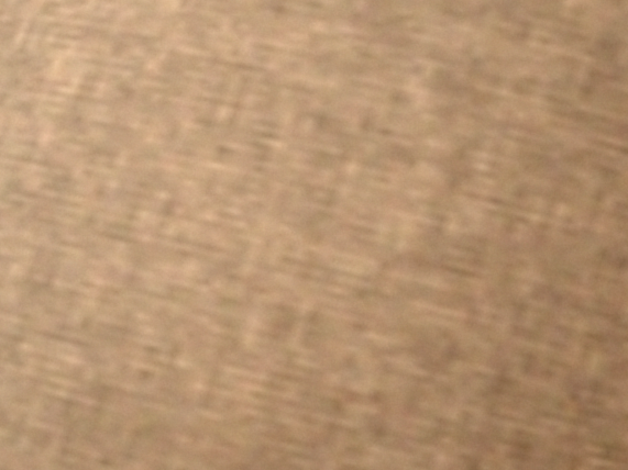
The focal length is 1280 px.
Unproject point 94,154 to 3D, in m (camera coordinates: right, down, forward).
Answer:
(-0.013, -0.005, 0.080)

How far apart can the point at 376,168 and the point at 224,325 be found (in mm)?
13

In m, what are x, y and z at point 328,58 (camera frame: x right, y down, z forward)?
(0.001, -0.010, 0.076)

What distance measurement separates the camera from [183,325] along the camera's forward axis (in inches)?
2.92

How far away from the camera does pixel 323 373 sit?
0.237 feet

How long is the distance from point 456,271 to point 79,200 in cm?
2.4

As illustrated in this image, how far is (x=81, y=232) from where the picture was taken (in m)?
0.078

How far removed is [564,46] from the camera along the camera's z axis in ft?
0.241

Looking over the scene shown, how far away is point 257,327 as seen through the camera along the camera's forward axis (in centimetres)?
7.3

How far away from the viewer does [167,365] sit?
7.4cm

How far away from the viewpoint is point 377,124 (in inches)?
2.94

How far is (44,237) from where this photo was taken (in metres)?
0.079

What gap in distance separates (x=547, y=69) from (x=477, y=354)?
0.055 feet

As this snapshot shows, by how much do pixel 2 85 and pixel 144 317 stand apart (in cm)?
2.1

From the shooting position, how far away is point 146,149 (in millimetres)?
79

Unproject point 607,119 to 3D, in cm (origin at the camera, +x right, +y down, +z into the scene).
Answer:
(1.7, -0.7, 7.3)

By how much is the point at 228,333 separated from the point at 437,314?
0.012m
